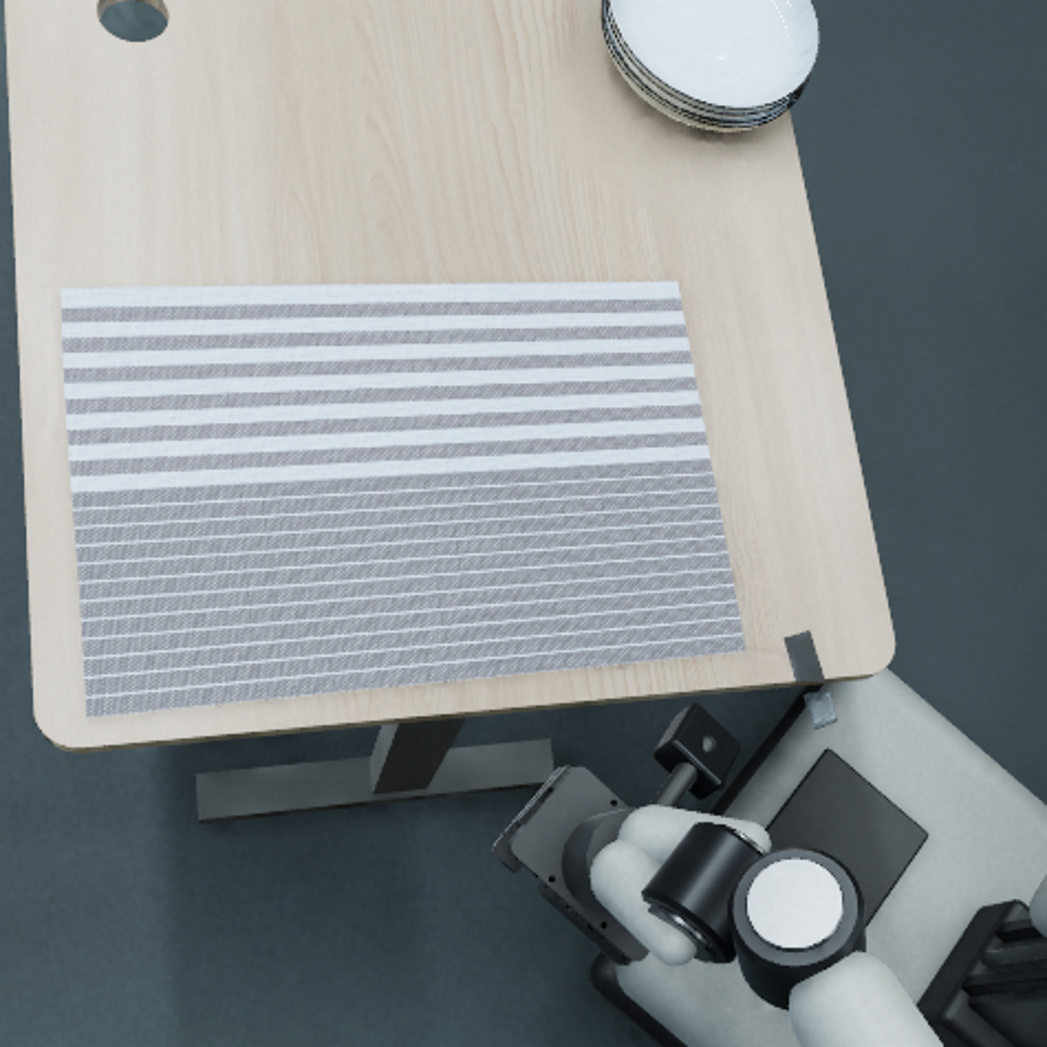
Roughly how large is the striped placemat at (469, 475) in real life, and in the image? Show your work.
Actual size ~ 44.4 cm
Endpoints: (72, 503), (709, 459)
Apparent size = sqrt((709 - 72)**2 + (503 - 459)**2) = 639 px
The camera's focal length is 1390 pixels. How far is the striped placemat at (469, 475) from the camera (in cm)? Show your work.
Depth = focal length * actual size / apparent size = 1390 * 44.4 / 639 = 96.6 cm
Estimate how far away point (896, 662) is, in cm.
180.8
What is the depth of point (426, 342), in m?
1.02
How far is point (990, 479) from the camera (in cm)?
193.0
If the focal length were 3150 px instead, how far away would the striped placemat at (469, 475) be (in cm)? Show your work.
Depth = focal length * actual size / apparent size = 3150 * 44.4 / 639 = 218.9 cm
